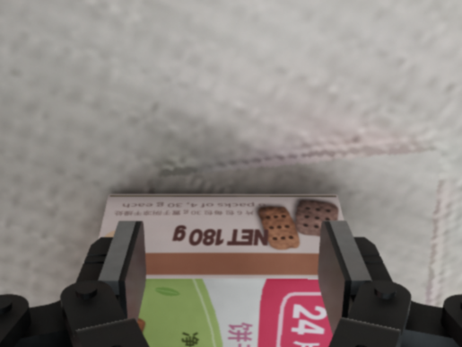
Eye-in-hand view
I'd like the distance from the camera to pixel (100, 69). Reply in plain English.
Its depth is about 0.240 m.
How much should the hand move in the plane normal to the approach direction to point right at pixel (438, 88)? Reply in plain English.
The alignment correction needed for pixel (438, 88) in the gripper's own frame is 0.078 m to the right and 0.032 m up.
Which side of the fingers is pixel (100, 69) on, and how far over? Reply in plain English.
Probably 0.048 m to the left.
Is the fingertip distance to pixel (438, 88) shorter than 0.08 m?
No
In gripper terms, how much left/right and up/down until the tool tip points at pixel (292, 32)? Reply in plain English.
0.022 m to the right and 0.053 m up should do it.
